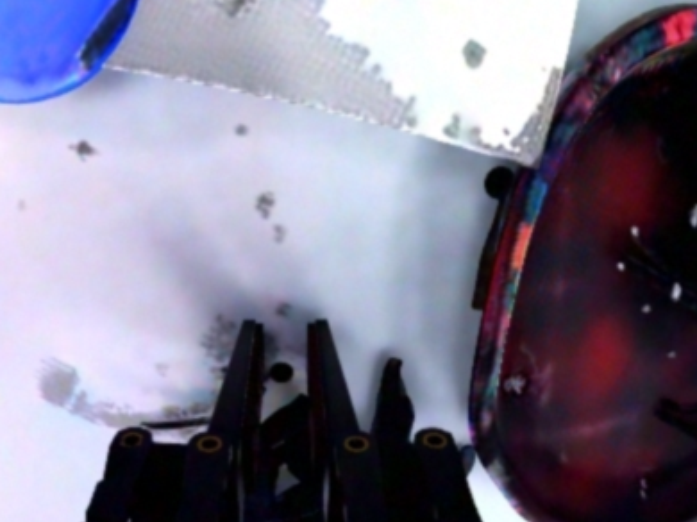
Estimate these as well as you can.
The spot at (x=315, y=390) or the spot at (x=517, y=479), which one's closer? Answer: spot at (x=315, y=390)
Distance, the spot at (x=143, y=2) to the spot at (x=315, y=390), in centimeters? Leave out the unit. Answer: 11.8
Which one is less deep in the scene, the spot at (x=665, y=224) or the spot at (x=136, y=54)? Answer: spot at (x=136, y=54)
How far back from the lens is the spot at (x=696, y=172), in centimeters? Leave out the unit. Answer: 18.7
